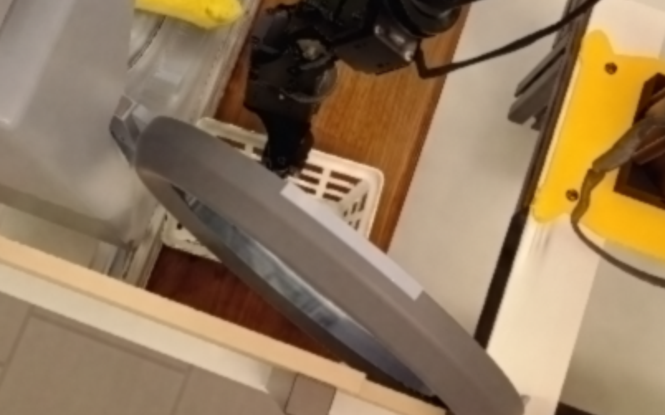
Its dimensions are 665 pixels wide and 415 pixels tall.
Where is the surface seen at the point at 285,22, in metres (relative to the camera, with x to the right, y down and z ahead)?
(-0.028, -0.107, 0.482)

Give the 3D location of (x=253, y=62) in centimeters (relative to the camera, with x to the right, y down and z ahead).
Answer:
(-4.6, -8.4, 48.2)

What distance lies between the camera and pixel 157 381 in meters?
1.481

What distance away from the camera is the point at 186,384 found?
58.47 inches

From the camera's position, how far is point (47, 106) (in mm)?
313

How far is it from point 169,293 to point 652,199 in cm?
36.1

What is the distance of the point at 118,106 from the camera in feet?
1.393

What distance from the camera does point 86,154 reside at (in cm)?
39.1

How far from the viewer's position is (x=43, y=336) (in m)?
1.474

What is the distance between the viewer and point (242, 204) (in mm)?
346

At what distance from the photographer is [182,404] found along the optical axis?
147.9 cm

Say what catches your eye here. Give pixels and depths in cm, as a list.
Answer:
- washing machine door (374, 329): 34.2 cm
- white basket (374, 182): 63.5 cm
